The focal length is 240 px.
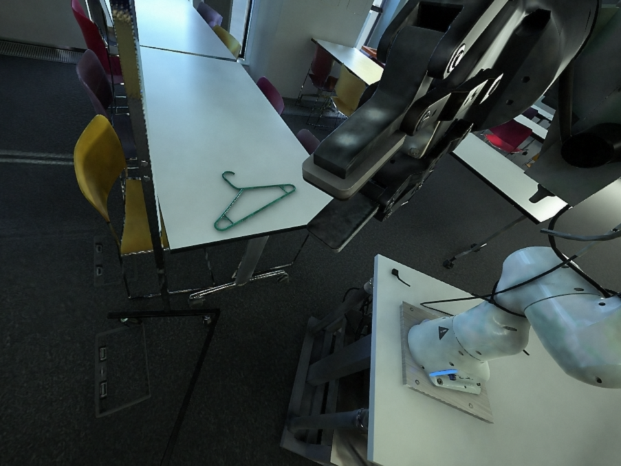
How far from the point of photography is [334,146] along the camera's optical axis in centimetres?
8.6

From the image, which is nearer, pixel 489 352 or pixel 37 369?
pixel 489 352

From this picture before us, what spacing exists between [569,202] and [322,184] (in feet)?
0.666

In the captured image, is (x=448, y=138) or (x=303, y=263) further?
(x=303, y=263)

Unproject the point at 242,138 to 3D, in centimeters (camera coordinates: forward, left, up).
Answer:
(112.8, 34.8, 46.0)

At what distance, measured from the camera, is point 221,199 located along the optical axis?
840 mm

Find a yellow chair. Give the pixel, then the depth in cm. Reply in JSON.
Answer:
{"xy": [92, 175], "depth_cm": 77.4}

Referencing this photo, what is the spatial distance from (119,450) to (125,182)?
44.55 inches

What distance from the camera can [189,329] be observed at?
1.177 metres

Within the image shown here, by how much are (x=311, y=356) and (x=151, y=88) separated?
1601 mm

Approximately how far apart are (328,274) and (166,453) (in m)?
1.270

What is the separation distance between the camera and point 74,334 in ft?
3.111

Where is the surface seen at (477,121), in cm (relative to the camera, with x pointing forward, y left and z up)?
(16.8, -9.8, 6.9)

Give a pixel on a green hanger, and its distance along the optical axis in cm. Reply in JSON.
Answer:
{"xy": [274, 201], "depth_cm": 93.1}

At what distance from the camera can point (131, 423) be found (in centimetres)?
88.2

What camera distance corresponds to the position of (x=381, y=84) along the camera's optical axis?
0.095m

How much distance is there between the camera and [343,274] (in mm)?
1848

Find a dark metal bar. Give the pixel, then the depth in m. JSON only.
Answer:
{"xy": [125, 24], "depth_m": 0.287}

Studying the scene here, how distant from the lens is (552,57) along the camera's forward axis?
13.1 cm

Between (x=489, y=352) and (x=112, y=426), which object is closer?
(x=489, y=352)
